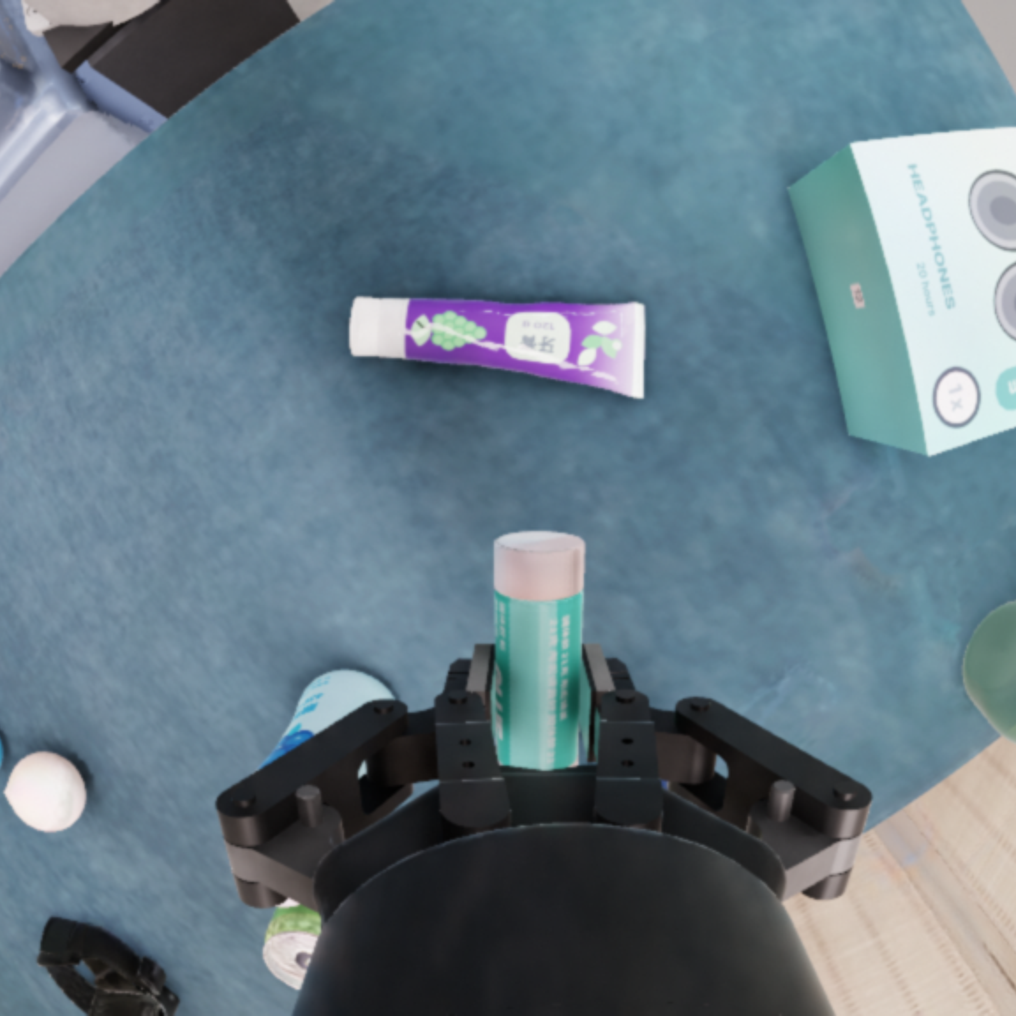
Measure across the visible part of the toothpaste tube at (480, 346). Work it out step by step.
Real size ≈ 16.4 cm
Endpoints: (349, 343), (643, 351)
Size in pixels = √((643 - 349)² + (351 - 343)²) = 294 px
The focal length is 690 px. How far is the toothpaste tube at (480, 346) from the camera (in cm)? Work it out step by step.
Depth = focal length · real size / size in pixels = 690 · 16.4 / 294 = 38.5 cm
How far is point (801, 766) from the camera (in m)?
0.132
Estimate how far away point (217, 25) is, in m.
0.403
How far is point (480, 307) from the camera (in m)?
0.361
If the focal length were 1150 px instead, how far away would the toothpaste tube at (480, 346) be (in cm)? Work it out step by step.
Depth = focal length · real size / size in pixels = 1150 · 16.4 / 294 = 64.1 cm
